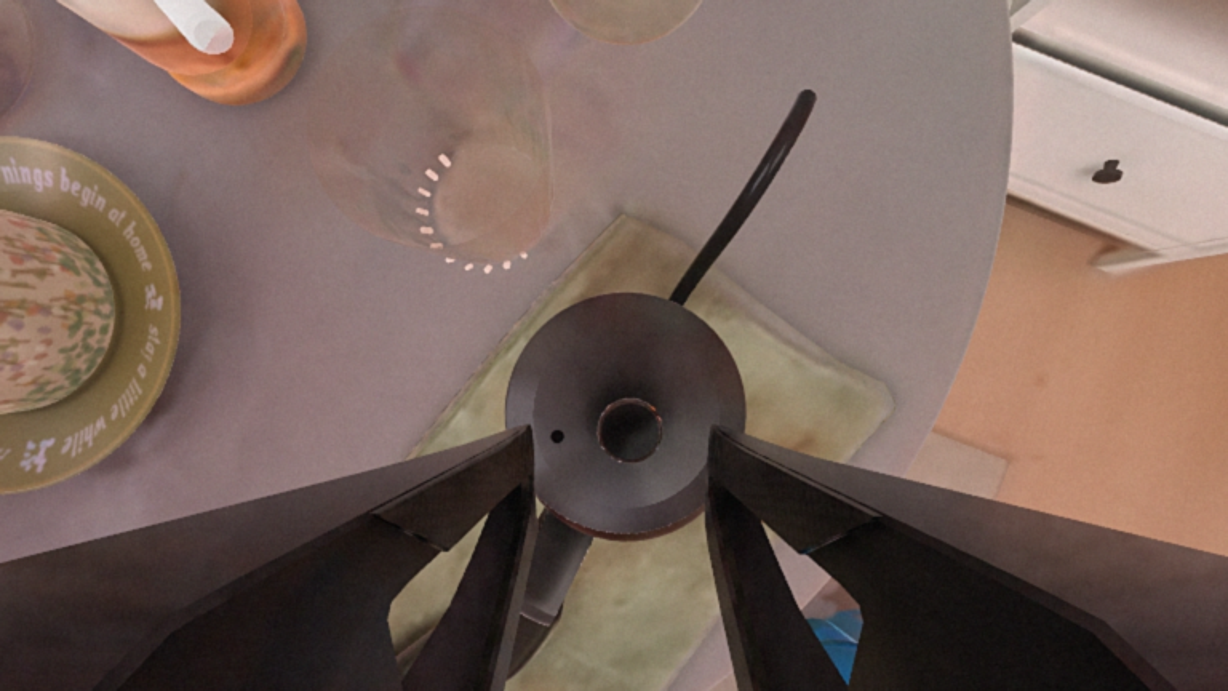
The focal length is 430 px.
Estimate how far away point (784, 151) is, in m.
0.131
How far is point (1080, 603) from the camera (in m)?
0.023
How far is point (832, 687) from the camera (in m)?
0.063
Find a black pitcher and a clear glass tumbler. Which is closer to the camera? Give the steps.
Black pitcher: at (539, 603), depth ≈ 13.4 cm
Clear glass tumbler: at (462, 157), depth ≈ 22.7 cm
Depths: 13.4 < 22.7
Closer to the camera: black pitcher
